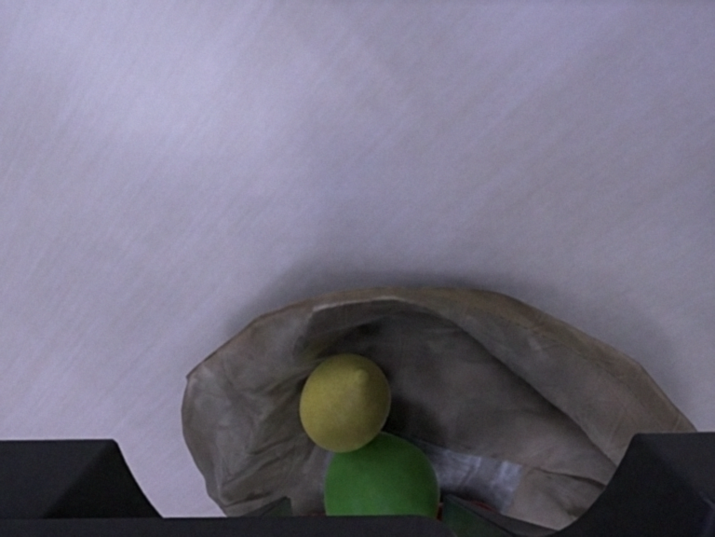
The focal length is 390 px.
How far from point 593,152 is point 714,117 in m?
0.031

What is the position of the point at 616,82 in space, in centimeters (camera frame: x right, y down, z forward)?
(7.4, -5.3, 11.1)

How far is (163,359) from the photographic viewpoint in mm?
185

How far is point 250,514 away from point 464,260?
0.337 ft

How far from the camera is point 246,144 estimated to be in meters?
0.139

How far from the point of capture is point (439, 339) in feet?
0.470

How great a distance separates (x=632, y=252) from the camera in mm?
126

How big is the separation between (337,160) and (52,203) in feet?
0.416

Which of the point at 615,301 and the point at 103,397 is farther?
the point at 103,397

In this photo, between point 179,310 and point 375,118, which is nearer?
point 375,118

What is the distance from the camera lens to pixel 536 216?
0.421 feet

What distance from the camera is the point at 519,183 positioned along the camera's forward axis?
125 mm

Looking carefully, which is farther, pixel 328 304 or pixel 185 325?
pixel 185 325

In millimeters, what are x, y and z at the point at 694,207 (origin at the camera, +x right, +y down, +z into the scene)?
(103, -19, 118)

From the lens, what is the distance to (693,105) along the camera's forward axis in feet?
0.358

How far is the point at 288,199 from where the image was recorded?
0.469 ft

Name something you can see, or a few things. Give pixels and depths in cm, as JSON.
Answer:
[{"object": "yellow toy lemon", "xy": [356, 409], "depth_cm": 12.7}]

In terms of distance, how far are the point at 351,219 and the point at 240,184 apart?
44 mm
